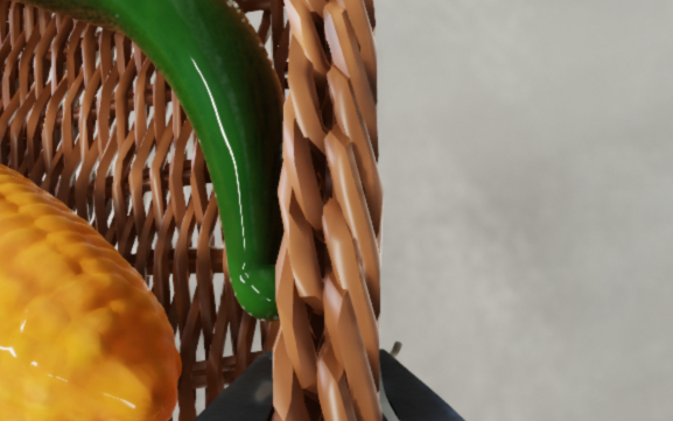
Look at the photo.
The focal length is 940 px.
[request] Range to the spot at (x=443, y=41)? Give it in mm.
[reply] Looking through the camera, the spot at (x=443, y=41) is about 277 mm away.
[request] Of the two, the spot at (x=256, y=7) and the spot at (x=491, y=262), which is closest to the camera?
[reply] In this photo, of the spot at (x=256, y=7) and the spot at (x=491, y=262), the one closer to the camera is the spot at (x=256, y=7).
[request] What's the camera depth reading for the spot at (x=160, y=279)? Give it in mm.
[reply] The scene depth at the spot at (x=160, y=279) is 184 mm.
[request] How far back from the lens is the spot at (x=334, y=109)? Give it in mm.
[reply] Along the camera's viewing axis, the spot at (x=334, y=109) is 121 mm out.
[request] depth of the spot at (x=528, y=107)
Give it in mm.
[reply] The spot at (x=528, y=107) appears at a camera distance of 256 mm.
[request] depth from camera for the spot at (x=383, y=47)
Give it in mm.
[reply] Along the camera's viewing axis, the spot at (x=383, y=47) is 287 mm out.
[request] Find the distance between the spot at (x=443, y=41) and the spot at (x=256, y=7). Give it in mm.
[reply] The distance from the spot at (x=443, y=41) to the spot at (x=256, y=7) is 85 mm.
